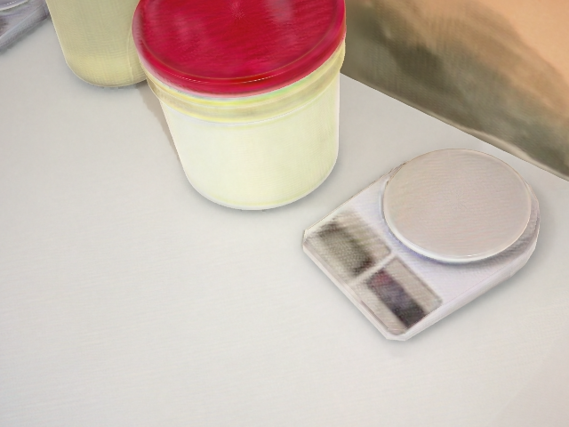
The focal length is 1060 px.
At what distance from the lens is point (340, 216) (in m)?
1.05

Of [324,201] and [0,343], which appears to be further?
[324,201]

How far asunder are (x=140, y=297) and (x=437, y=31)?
396 mm

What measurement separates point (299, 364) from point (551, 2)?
1.296 ft

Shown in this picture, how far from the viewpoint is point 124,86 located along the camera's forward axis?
4.058 feet

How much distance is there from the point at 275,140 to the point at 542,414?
347 mm

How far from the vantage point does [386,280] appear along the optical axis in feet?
3.26

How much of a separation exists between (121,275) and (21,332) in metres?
0.11

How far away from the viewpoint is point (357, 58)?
1177 millimetres

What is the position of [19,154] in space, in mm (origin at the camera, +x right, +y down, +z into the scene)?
(-295, -66, 1180)

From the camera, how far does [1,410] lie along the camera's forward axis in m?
0.96

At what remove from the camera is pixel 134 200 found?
1117mm

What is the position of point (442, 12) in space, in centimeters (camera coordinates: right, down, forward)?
(15.5, -19.8, 104.0)

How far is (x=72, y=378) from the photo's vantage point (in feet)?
3.21

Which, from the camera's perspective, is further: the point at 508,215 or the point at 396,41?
the point at 396,41

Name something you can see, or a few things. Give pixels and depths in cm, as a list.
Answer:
- white kitchen scale (436,211): 101.9 cm

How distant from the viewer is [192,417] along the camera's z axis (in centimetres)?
93.9

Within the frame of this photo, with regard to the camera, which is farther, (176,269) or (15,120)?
(15,120)
